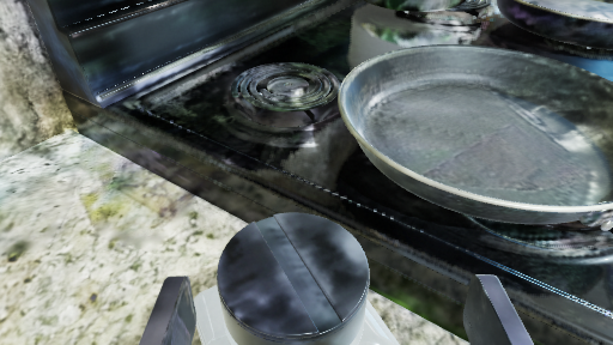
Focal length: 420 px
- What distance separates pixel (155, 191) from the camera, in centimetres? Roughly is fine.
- Looks like 44 cm.
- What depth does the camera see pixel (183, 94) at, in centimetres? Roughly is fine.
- Around 50 cm.
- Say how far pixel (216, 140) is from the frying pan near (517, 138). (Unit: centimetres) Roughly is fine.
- Close to 29 cm.
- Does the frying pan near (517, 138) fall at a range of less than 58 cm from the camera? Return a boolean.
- True
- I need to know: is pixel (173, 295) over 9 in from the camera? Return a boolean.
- False
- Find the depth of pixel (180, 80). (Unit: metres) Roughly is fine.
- I'd estimate 0.51 m.
